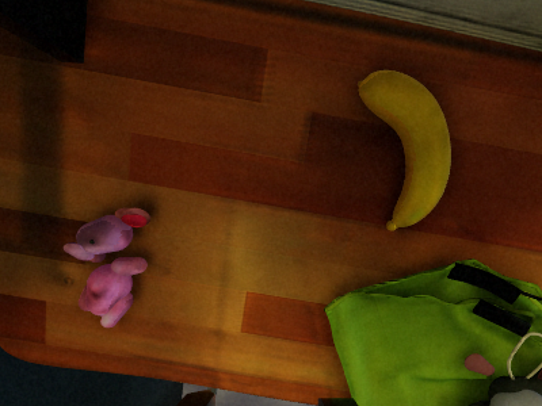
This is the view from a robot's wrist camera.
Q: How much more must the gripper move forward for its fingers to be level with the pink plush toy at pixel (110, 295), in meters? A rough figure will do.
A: about 0.05 meters
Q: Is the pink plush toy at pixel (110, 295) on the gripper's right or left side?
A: left
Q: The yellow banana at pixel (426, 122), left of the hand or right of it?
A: right
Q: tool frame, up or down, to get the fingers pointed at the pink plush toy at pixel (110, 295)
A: up
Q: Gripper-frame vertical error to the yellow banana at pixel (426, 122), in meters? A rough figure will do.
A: 0.13 meters up
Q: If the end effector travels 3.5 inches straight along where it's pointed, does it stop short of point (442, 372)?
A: no
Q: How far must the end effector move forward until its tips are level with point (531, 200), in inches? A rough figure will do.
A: about 3 inches
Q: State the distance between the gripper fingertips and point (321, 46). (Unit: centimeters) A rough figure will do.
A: about 19 centimeters
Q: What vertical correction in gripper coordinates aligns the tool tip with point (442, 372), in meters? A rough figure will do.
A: 0.02 meters down
